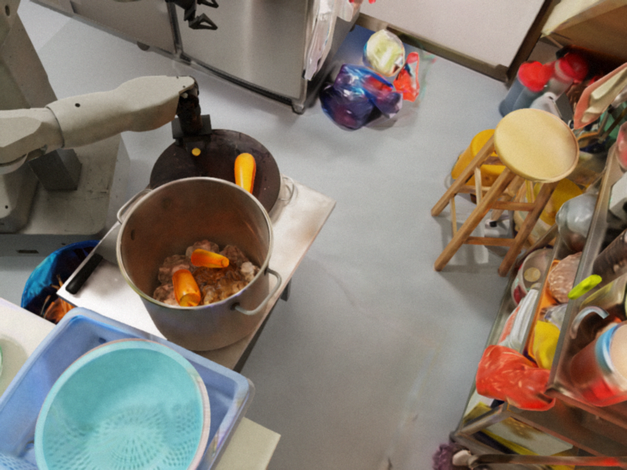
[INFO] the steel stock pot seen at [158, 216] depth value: 1.23 m
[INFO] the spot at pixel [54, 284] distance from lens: 1.81 m
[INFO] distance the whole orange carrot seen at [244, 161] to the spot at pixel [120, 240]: 0.47 m
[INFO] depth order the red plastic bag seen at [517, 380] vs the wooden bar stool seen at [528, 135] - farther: the wooden bar stool
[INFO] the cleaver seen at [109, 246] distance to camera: 1.41 m
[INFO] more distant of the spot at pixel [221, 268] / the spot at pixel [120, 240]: the spot at pixel [221, 268]
